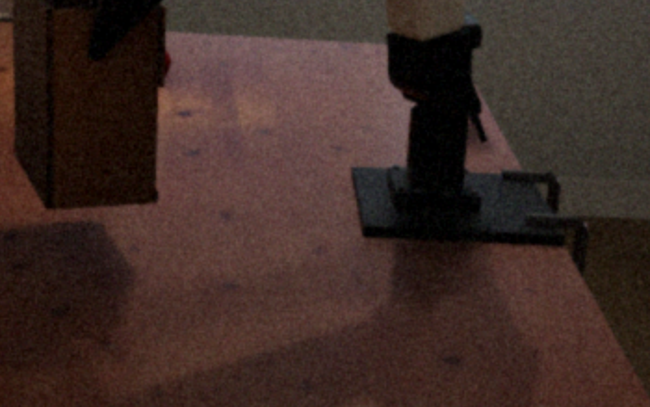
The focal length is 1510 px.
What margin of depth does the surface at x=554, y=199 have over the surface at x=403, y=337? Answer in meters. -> 0.40 m.
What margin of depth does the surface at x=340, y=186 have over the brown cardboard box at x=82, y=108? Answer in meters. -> 0.32 m.
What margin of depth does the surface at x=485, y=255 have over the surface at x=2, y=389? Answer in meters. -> 0.34 m.
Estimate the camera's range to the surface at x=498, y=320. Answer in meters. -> 1.31 m.
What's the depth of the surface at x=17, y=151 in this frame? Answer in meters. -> 1.44 m.
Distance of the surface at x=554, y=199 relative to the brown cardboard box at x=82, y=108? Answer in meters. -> 0.59 m.
